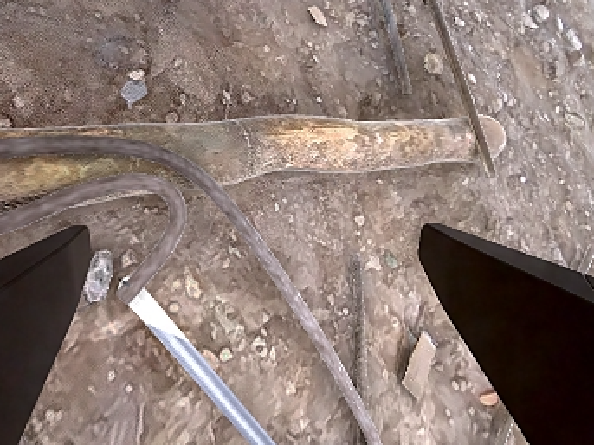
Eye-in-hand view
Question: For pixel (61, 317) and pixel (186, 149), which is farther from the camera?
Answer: pixel (186, 149)

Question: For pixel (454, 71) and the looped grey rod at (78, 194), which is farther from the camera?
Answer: pixel (454, 71)

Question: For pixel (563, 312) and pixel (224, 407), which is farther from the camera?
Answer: pixel (224, 407)

